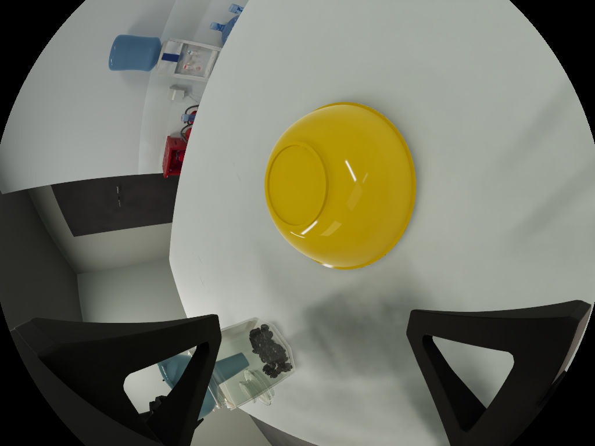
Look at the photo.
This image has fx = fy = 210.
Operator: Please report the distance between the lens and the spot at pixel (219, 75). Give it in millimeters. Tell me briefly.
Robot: In camera coordinates, the spot at pixel (219, 75) has a depth of 335 millimeters.
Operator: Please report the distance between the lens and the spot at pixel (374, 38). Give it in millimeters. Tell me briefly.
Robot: In camera coordinates, the spot at pixel (374, 38) has a depth of 125 millimeters.
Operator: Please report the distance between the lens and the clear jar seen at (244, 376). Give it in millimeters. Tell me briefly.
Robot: In camera coordinates, the clear jar seen at (244, 376) has a depth of 204 millimeters.
